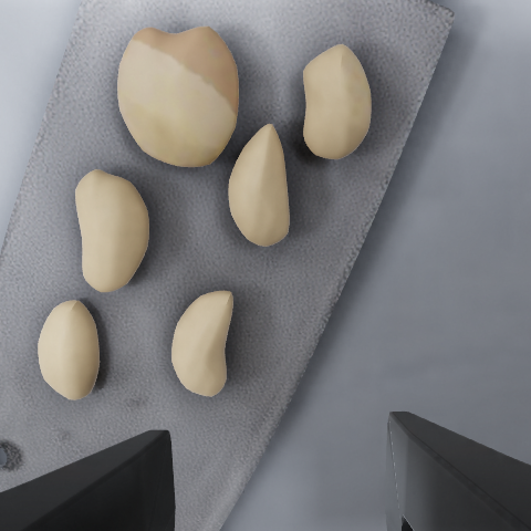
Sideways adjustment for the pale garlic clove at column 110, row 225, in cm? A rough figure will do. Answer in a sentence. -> The TCP must translate sideways to align with the pale garlic clove at column 110, row 225, by 5 centimeters left.
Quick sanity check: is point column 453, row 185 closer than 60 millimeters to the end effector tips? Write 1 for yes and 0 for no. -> 0
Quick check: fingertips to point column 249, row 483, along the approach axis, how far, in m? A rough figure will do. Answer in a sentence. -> Projected onto the approach axis, the distance from the fingertips to point column 249, row 483 comes to 0.11 meters.
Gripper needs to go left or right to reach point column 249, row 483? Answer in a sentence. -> Aligning the TCP with point column 249, row 483 requires a shift to the left.
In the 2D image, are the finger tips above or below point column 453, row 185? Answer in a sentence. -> In the 2D image, the finger tips are below point column 453, row 185.
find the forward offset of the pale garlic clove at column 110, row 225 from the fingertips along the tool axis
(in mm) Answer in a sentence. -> To be level with the pale garlic clove at column 110, row 225, the gripper must still advance 94 millimeters.
